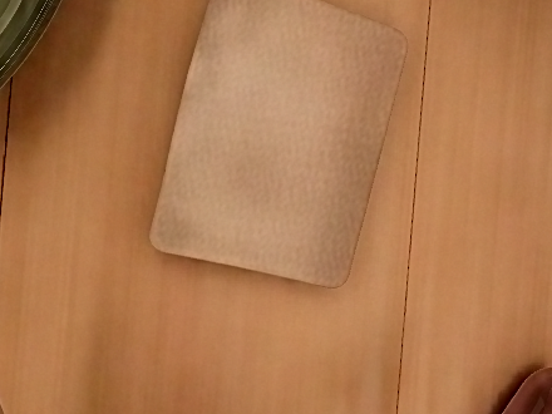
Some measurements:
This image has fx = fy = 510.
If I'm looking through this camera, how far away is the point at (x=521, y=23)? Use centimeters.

20.2 cm

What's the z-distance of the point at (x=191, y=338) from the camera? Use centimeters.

20.0 cm

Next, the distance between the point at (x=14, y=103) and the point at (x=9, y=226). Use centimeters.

4.6 cm

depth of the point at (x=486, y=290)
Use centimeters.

20.3 cm

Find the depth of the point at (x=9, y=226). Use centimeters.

19.8 cm

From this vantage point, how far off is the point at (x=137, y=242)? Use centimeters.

19.9 cm

